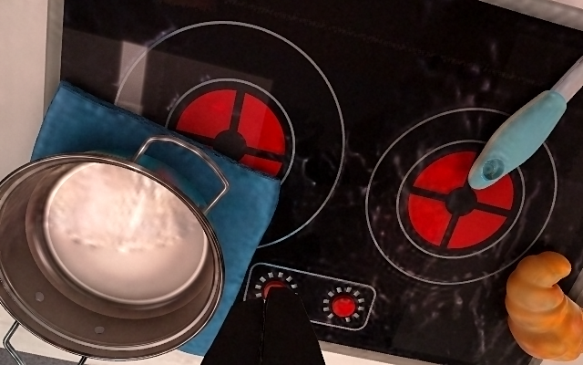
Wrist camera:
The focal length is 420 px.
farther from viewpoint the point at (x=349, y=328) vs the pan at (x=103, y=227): point at (x=349, y=328)
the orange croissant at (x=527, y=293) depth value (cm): 20
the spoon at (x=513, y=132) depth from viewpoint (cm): 18
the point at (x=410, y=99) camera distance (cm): 19
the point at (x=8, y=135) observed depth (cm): 20
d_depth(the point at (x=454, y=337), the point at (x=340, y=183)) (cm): 3
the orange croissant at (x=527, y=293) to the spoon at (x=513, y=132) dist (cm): 8
